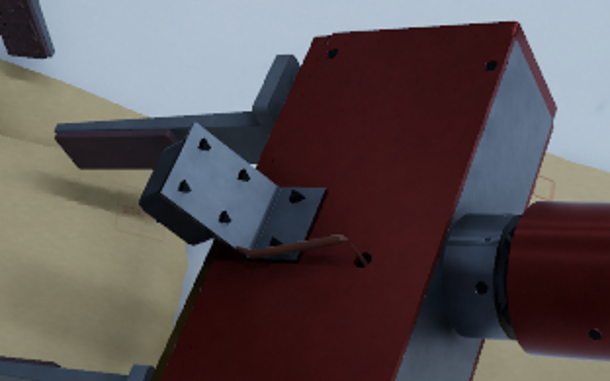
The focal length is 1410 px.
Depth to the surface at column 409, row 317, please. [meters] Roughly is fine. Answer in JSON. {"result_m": 0.38}
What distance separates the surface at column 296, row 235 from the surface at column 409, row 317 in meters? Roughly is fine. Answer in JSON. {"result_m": 0.05}
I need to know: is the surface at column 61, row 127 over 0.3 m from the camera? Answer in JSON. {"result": true}
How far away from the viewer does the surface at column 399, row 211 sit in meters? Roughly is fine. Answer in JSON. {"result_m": 0.41}
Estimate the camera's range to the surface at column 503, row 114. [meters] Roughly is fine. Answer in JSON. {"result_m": 0.43}
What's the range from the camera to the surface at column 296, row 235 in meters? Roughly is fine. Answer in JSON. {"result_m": 0.42}
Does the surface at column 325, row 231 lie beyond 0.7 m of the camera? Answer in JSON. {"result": false}
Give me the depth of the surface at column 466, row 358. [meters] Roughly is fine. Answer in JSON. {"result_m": 0.41}
